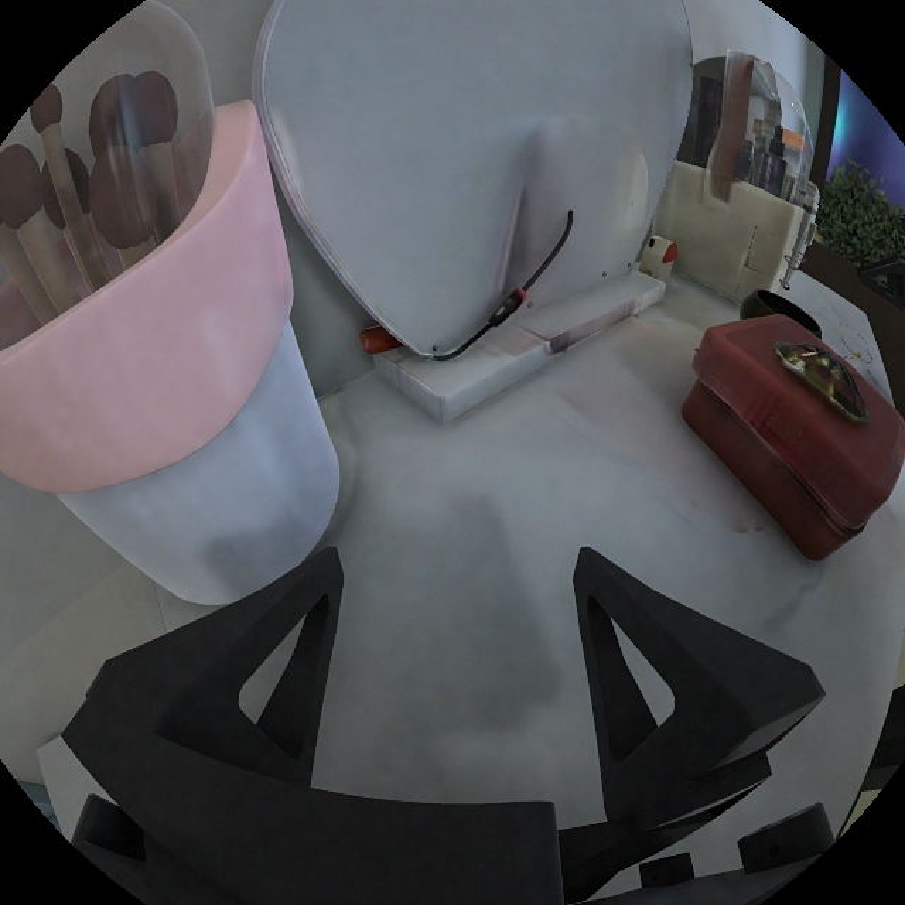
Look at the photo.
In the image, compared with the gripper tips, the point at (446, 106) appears higher.
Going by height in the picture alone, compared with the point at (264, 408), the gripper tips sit lower.
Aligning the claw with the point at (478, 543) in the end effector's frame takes 1 centimeter right and 3 centimeters down.
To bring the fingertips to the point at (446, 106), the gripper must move 1 centimeter left, 17 centimeters up and 10 centimeters forward.
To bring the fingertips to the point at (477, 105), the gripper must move 1 centimeter right, 18 centimeters up and 12 centimeters forward.
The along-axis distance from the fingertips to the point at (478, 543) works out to 5 centimeters.
